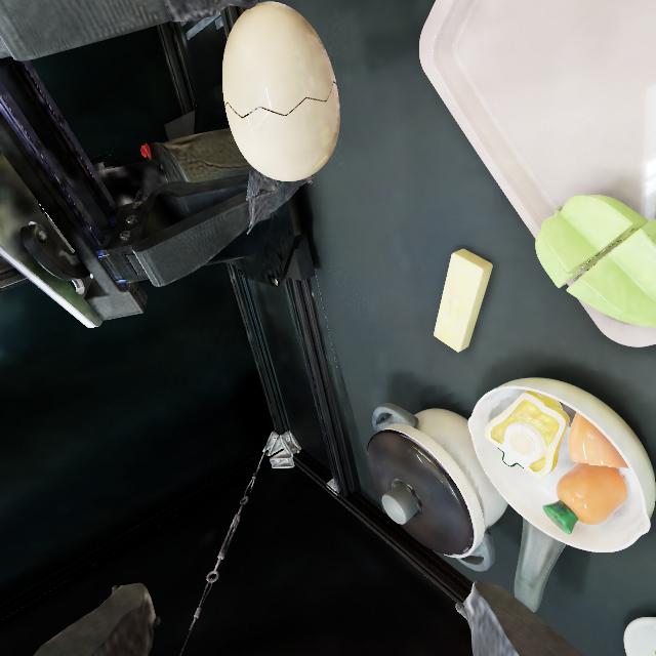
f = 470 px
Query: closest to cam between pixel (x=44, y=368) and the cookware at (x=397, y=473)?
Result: the cookware at (x=397, y=473)
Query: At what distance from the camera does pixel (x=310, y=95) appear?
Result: 158 mm
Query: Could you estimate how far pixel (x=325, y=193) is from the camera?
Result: 438 mm
